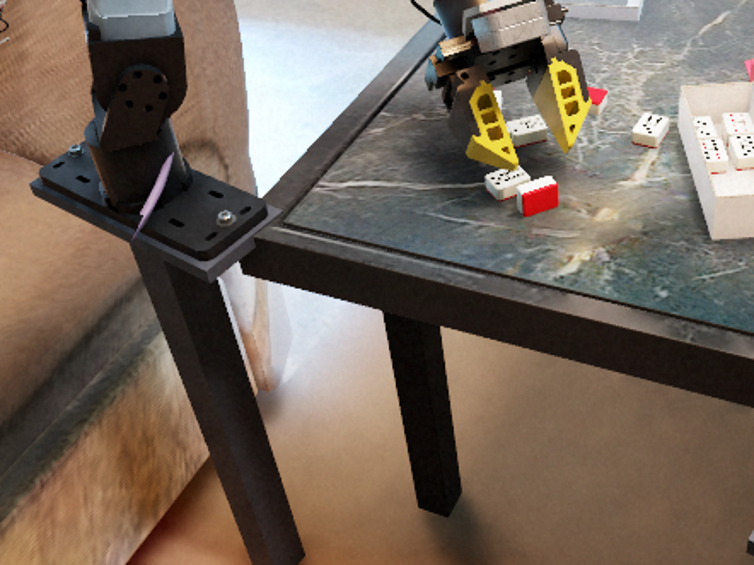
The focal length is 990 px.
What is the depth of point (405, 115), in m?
0.853
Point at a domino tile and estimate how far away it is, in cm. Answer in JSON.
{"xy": [545, 200], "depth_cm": 73.0}
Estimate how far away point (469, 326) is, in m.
0.702
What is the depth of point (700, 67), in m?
0.880
